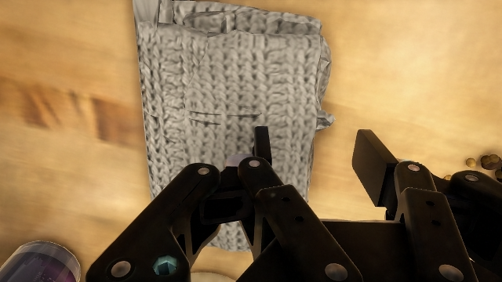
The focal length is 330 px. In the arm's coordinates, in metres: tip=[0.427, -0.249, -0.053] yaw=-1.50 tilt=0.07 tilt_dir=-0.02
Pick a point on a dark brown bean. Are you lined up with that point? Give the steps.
Dark brown bean: pixel (491, 165)
Spot straight below the gripper: (306, 134)
Offset right in the image ≈ 0.112 m
Offset up in the image ≈ -0.019 m
Image right, in the arm's axes = (cos(yaw), sin(yaw)) = (cos(-1.50), sin(-1.50)) = (0.071, -0.997)
Image up, in the arm's axes = (-sin(yaw), cos(yaw)) = (0.997, 0.071)
Move = offset right × image right + offset up × image up = 0.112 × (0.071, -0.997) + (-0.019) × (0.997, 0.071) = (-0.011, -0.113) m
New position = tip + move = (0.427, -0.249) + (-0.011, -0.113) = (0.416, -0.362) m
Distance to move = √((-0.011)² + (-0.113)²) = 0.114 m
Lined up (within 0.02 m)? 0.114 ≥ 0.02, so no
